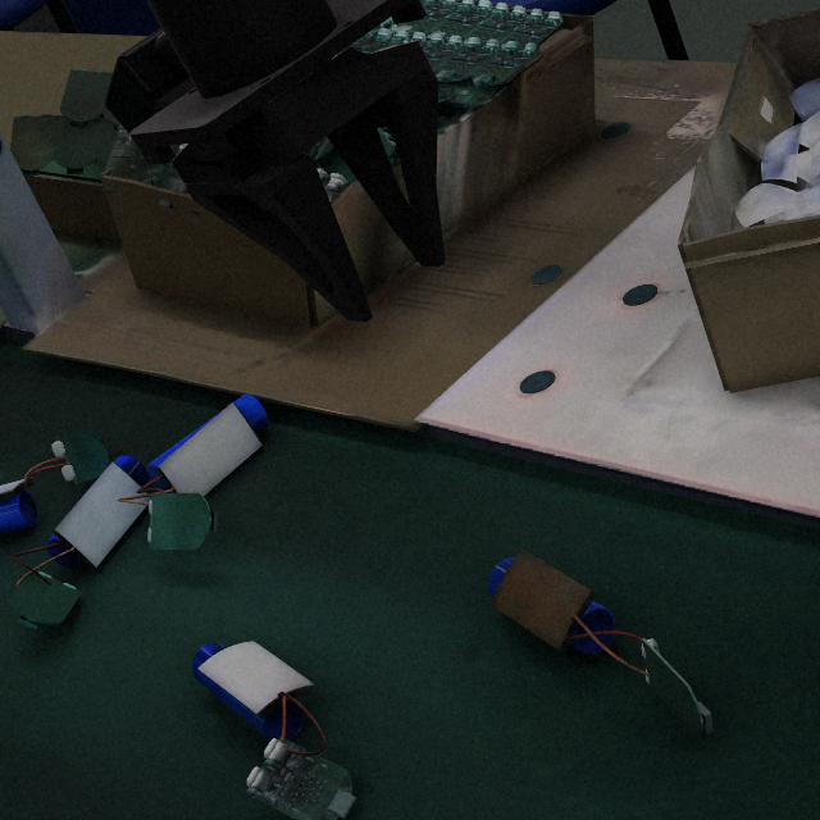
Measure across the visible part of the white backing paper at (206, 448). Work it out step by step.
Physical size ≈ 2.7 cm
Opposite edges: (194, 434), (227, 473)
Apparent size = √((227 - 194)² + (473 - 434)²) = 51 px
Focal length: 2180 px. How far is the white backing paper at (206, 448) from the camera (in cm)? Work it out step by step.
Distance = focal length · physical size / apparent size = 2180 · 2.7 / 51 = 115.4 cm
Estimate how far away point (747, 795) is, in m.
0.777
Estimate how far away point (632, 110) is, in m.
1.248
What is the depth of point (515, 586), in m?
0.893
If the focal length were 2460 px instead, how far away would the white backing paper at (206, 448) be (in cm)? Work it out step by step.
Distance = focal length · physical size / apparent size = 2460 · 2.7 / 51 = 130.2 cm
